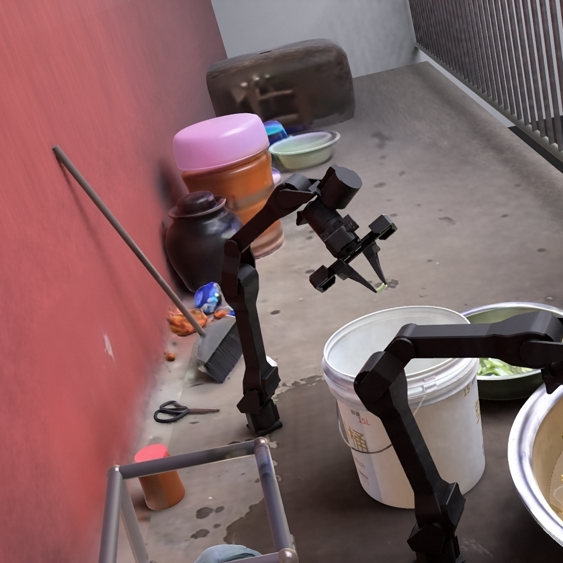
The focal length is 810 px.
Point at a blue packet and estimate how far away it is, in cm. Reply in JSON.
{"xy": [209, 304], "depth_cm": 251.6}
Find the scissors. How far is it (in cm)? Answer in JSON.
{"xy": [184, 408], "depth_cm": 200.8}
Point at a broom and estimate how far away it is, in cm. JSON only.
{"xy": [220, 340], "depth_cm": 220.4}
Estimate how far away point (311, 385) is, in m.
1.990
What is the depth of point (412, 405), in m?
1.381
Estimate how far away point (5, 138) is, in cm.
161.8
